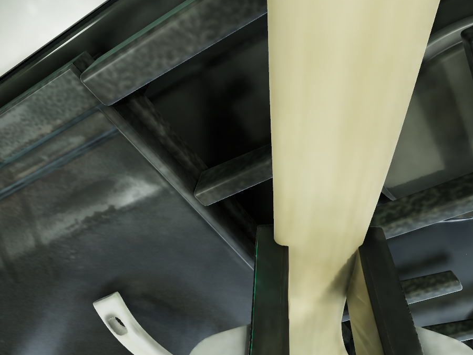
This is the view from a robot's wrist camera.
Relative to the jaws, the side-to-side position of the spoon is 0.084 metres to the left.
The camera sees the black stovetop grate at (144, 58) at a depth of 0.125 metres.
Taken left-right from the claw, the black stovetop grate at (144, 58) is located 0.053 metres to the left.
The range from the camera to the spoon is 0.225 metres.
